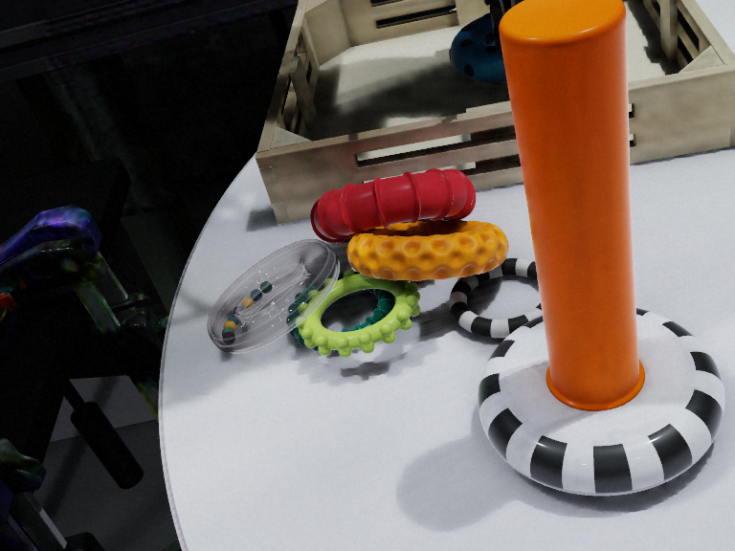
The z-distance from the camera to the clear ring at (276, 313) is four hundred forty-four millimetres.
A straight line from the orange ring at (405, 252) to the clear ring at (276, 313) would be seventy-three millimetres long.
Measured in 3D, the distance from the red ring at (363, 199) to the orange post at (615, 398) is one hundred seventy-one millimetres.
Along the camera's viewing axis, the red ring at (363, 199) is four hundred sixty-two millimetres out.
Of the lime green ring at (358, 339) and the orange post at (615, 398), the one sitting further away is the lime green ring.
